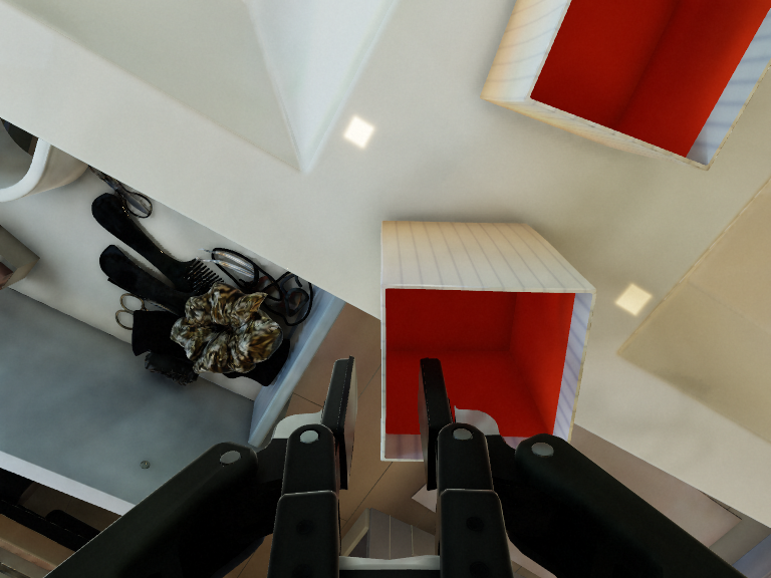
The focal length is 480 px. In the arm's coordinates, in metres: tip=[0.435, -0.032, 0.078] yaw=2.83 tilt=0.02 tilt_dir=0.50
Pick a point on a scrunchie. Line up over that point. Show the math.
Scrunchie: pixel (235, 306)
Spot straight below the gripper: (388, 285)
Gap right in the picture ≈ -0.160 m
Gap up in the picture ≈ -0.111 m
Picture right, in the arm's axes = (cos(yaw), sin(yaw)) = (cos(2.83), sin(2.83)) = (-0.952, 0.307)
Picture up, in the arm's axes = (-sin(yaw), cos(yaw)) = (-0.307, -0.952)
Move = gap right · picture right + gap up · picture up = -0.160 · (-0.952, 0.307) + (-0.111) · (-0.307, -0.952) = (0.186, 0.057) m
Target = tip + move = (0.435, -0.032) + (0.186, 0.057) = (0.621, 0.025) m
Distance to move = √(0.186² + 0.057²) = 0.195 m
Lined up before the move (within 0.02 m)? 0.195 ≥ 0.02, so no
